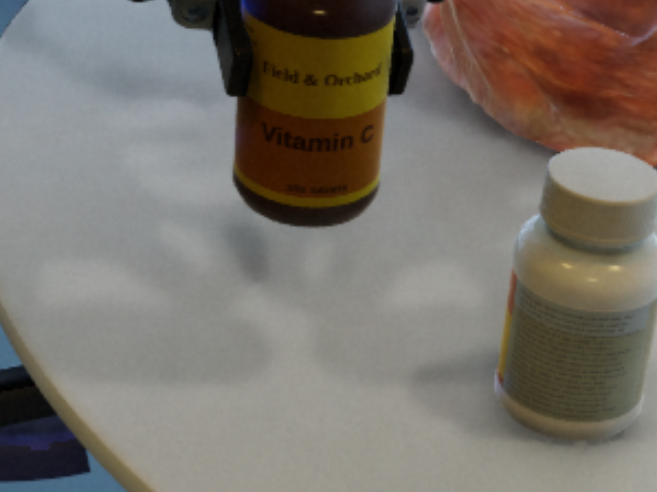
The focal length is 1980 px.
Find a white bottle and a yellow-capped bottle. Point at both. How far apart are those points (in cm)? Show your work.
White bottle: at (576, 297), depth ≈ 66.9 cm
Yellow-capped bottle: at (321, 124), depth ≈ 64.2 cm
Gap across the image ≈ 9.9 cm
Depth gap = 66.9 − 64.2 = 2.7 cm
Distance = √(gap across the image² + depth gap²) = √(9.9² + 2.7²) = 10.3 cm
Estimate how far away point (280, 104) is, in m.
0.638
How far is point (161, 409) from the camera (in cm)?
68.4
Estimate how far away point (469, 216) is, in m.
0.831
